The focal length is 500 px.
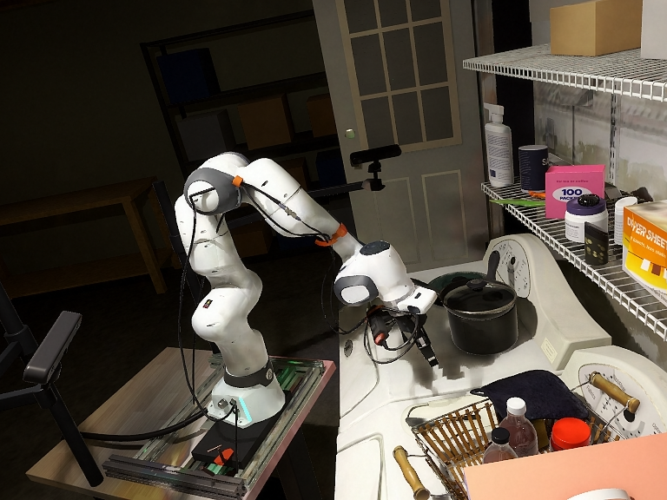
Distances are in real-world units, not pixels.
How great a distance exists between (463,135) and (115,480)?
2230 millimetres

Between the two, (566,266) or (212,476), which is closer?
(212,476)

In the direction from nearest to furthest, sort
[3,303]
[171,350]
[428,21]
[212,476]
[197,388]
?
1. [3,303]
2. [212,476]
3. [197,388]
4. [171,350]
5. [428,21]

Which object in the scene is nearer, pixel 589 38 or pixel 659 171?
pixel 589 38

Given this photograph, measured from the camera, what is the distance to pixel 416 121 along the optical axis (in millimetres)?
2682

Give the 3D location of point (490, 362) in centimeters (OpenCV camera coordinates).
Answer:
(40.9, 29.3, 127.6)

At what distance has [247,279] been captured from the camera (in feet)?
4.227

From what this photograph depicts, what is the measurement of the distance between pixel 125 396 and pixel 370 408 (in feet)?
3.031

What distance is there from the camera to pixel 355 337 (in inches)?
62.76

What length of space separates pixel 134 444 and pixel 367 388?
2.353ft

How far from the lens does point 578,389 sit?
3.532ft

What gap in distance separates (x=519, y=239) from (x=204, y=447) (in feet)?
3.623

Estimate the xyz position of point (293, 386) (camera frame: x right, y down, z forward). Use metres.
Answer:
(-0.123, 0.430, 1.570)

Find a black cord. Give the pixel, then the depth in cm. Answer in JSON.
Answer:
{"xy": [121, 437], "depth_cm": 143.2}

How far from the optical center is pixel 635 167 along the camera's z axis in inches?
52.23

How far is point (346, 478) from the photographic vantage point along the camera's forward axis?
1114mm

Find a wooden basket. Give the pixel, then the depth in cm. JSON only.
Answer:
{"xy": [408, 468], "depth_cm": 84.2}

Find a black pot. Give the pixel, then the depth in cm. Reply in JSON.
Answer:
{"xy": [466, 337], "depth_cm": 129.6}

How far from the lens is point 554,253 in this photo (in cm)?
199.0

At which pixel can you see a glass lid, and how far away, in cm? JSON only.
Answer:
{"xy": [502, 297], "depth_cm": 127.2}

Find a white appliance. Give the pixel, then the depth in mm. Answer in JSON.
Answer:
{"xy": [358, 486], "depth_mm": 1067}

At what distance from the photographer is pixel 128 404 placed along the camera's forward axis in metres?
1.666
